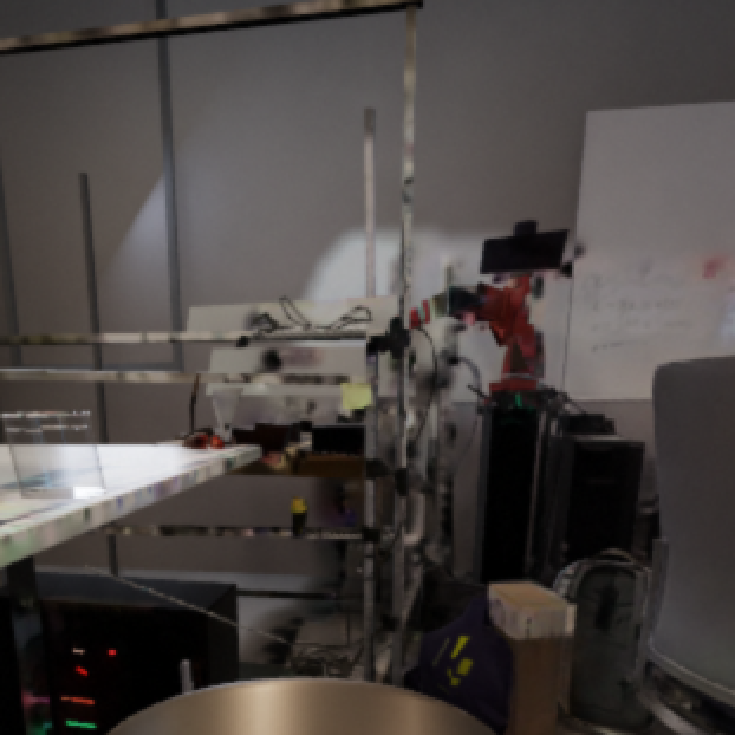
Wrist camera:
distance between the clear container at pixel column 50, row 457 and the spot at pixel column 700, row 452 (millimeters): 988
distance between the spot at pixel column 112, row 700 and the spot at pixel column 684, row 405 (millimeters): 1316
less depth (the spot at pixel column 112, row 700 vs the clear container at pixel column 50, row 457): clear container at pixel column 50, row 457
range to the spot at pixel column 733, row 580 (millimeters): 1045
